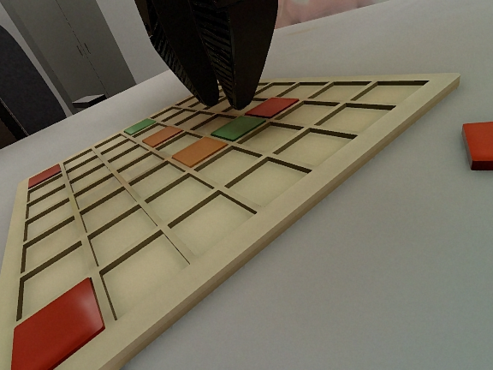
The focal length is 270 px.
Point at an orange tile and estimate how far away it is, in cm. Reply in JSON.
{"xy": [201, 151], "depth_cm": 15.3}
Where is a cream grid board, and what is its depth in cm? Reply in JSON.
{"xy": [145, 272], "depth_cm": 9.3}
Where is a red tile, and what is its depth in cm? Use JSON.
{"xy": [50, 340], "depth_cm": 7.8}
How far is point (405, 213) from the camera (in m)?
0.081
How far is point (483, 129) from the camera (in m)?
0.094
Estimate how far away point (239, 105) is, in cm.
14.7
